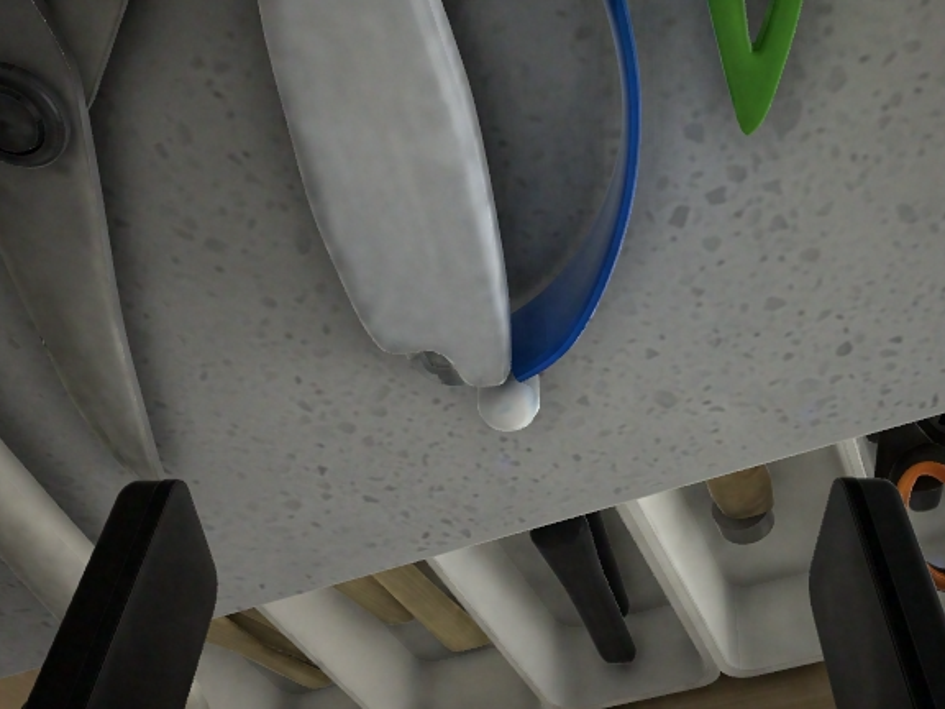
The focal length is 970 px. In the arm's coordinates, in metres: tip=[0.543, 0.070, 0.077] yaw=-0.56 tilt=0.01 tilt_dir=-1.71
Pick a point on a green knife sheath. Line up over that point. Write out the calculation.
Green knife sheath: at (780, 22)
Spot straight below the gripper: (522, 157)
Offset right in the image ~ 0.041 m
Offset up in the image ~ 0.032 m
Image right, in the arm's axes = (cos(yaw), sin(yaw)) = (cos(-0.56), sin(-0.56)) = (0.847, -0.531)
Image up, in the arm's axes = (-sin(yaw), cos(yaw)) = (0.531, 0.847)
Move = offset right * image right + offset up * image up = 0.041 * (0.847, -0.531) + 0.032 * (0.531, 0.847) = (0.052, 0.005) m
Goal = tip + move = (0.543, 0.070) + (0.052, 0.005) = (0.595, 0.075) m
Distance to move = sqrt(0.052**2 + 0.005**2) = 0.052 m
Already lined up (within 0.02 m)? 0.052 >= 0.02, so no
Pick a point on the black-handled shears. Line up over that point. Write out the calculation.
Black-handled shears: at (10, 107)
Spot straight below the gripper: (522, 157)
Offset right in the image ~ -0.084 m
Offset up in the image ~ 0.018 m
Image right, in the arm's axes = (cos(yaw), sin(yaw)) = (cos(-0.56), sin(-0.56)) = (0.847, -0.531)
Image up, in the arm's axes = (-sin(yaw), cos(yaw)) = (0.531, 0.847)
Move = offset right * image right + offset up * image up = -0.084 * (0.847, -0.531) + 0.018 * (0.531, 0.847) = (-0.062, 0.060) m
Goal = tip + move = (0.543, 0.070) + (-0.062, 0.060) = (0.481, 0.130) m
Distance to move = sqrt((-0.062)**2 + 0.060**2) = 0.086 m
Already lined up (within 0.02 m)? 0.086 >= 0.02, so no
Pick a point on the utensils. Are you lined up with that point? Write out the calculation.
Utensils: at (561, 548)
Spot straight below the gripper: (522, 157)
Offset right in the image ~ 0.013 m
Offset up in the image ~ -0.267 m
Image right, in the arm's axes = (cos(yaw), sin(yaw)) = (cos(-0.56), sin(-0.56)) = (0.847, -0.531)
Image up, in the arm's axes = (-sin(yaw), cos(yaw)) = (0.531, 0.847)
Move = offset right * image right + offset up * image up = 0.013 * (0.847, -0.531) + (-0.267) * (0.531, 0.847) = (-0.131, -0.233) m
Goal = tip + move = (0.543, 0.070) + (-0.131, -0.233) = (0.412, -0.163) m
Distance to move = sqrt((-0.131)**2 + (-0.233)**2) = 0.267 m
Lined up (within 0.02 m)? 0.267 >= 0.02, so no
